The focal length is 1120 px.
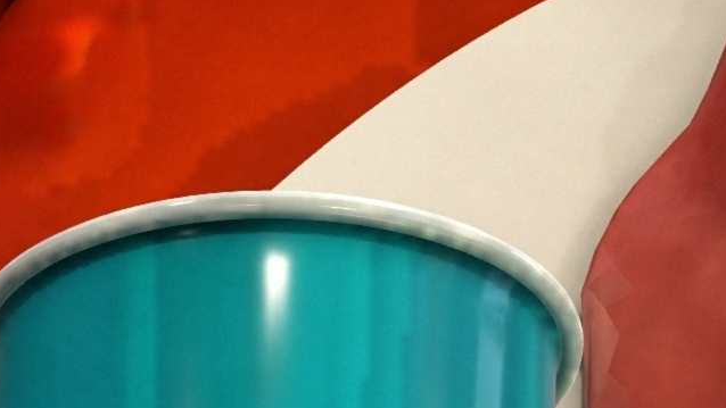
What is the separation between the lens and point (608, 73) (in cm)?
33.3

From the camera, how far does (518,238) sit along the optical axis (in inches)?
11.46

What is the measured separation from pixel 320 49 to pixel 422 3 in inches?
3.44

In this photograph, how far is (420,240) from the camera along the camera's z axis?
145mm

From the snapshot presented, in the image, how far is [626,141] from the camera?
31.6cm

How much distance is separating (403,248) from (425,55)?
65.9 cm

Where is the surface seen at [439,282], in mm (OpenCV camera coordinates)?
(10, 10, 144)

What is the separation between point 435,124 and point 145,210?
0.181 meters

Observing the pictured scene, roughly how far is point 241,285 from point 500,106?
194mm

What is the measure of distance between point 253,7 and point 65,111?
16.1 centimetres

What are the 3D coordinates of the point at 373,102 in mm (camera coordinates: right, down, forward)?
(7, -68, 762)

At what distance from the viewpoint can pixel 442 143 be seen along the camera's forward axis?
1.013 ft

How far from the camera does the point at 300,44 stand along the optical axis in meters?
0.791

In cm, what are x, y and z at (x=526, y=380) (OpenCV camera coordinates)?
(2.2, 2.3, 15.0)

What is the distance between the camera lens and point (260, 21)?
804 millimetres

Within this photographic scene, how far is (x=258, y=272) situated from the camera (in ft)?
0.451

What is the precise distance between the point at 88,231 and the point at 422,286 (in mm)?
43

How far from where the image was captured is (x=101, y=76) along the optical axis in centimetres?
76.1
